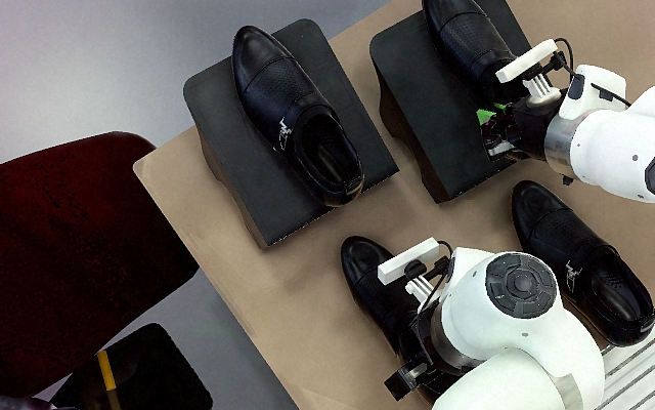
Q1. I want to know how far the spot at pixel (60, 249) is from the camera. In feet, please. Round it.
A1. Roughly 6ft.

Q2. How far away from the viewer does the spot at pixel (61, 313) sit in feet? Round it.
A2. Roughly 5ft.

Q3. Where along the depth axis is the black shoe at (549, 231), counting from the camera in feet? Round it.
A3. Roughly 5ft.

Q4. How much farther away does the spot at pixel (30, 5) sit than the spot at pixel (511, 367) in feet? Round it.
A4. Roughly 5ft.

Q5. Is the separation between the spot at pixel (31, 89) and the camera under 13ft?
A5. Yes.

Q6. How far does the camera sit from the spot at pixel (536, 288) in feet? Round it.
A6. Roughly 3ft.

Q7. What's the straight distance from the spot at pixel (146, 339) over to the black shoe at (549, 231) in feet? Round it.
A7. Roughly 2ft.

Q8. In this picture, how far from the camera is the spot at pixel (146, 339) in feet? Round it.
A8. Roughly 6ft.

